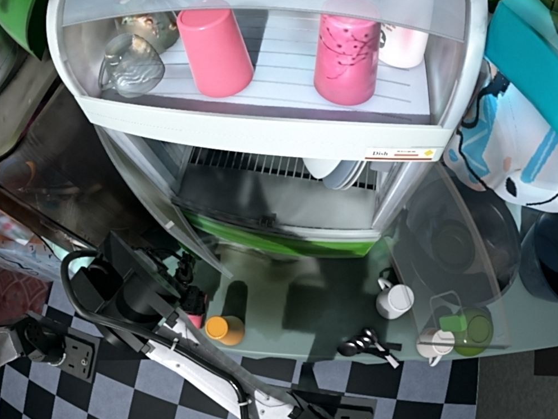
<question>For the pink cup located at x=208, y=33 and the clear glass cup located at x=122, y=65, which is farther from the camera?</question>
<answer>the clear glass cup</answer>
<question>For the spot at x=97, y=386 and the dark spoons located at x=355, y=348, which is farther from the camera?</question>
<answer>the spot at x=97, y=386</answer>
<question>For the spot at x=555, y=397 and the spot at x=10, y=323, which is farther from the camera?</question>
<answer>the spot at x=555, y=397</answer>
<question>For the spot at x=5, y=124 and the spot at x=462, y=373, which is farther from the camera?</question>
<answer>the spot at x=462, y=373</answer>
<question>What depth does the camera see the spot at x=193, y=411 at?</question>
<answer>around 56.6 inches</answer>
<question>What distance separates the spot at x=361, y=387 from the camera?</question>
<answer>around 56.6 inches</answer>
